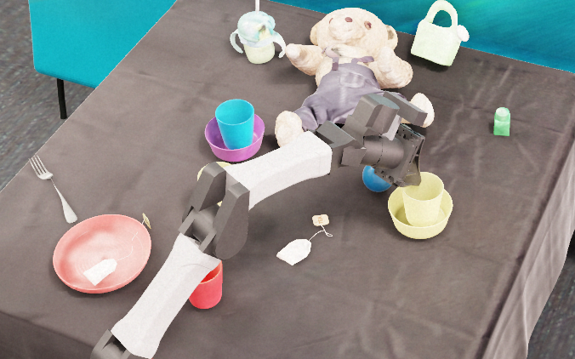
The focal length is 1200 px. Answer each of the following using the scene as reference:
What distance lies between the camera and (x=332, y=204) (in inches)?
90.19

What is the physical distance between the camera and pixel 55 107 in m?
3.411

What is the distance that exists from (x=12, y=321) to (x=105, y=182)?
0.343m

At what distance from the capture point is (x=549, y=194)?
227.5 cm

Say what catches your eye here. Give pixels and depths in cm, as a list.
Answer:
- yellow cup [418,202]: 213.8 cm
- red plate [92,233]: 228.0 cm
- green watering can [426,46]: 251.5 cm
- blue cup [242,117]: 241.5 cm

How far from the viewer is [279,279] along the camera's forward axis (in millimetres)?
2170

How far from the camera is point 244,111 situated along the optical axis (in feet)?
7.881

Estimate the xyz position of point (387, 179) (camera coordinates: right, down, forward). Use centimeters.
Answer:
(17.7, -0.1, 212.7)

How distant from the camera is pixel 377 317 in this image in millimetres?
2092

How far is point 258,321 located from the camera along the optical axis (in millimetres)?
2106

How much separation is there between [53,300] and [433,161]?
30.24 inches

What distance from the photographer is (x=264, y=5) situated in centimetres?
275.1

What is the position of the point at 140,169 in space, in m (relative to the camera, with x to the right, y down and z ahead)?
(-0.290, -0.020, 2.397)

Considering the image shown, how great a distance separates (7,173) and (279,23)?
962 mm

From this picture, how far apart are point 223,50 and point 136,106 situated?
246 millimetres
